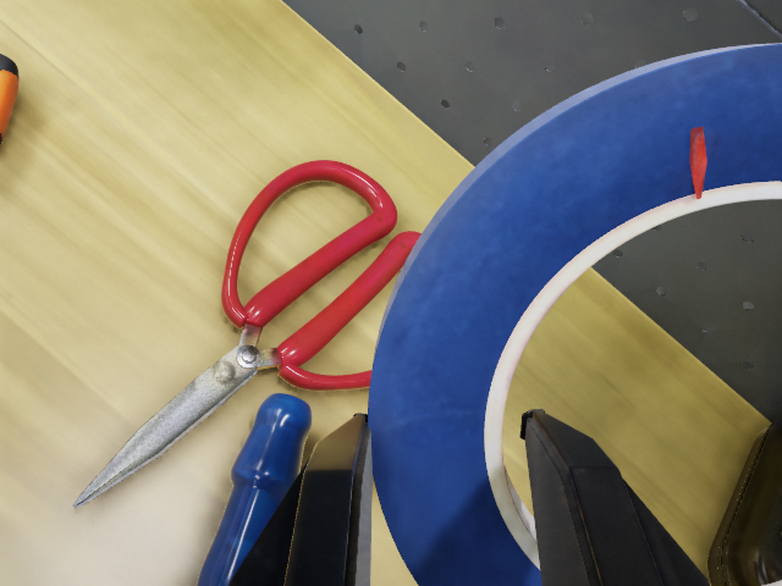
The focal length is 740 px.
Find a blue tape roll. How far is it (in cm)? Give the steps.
Position in the image: (516, 203)
Endpoints: (396, 546), (704, 51)
Span in the image = √((704 - 396)² + (546 - 51)²) = 583 px
Actual span ≈ 9.0 cm
Depth = focal length × actual span / span in the image = 740 × 9.0 / 583 = 11.4 cm
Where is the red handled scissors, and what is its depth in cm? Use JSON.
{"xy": [317, 265], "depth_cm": 27.6}
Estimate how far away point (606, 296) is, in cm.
33.5
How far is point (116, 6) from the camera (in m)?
0.304
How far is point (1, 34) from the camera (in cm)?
28.1
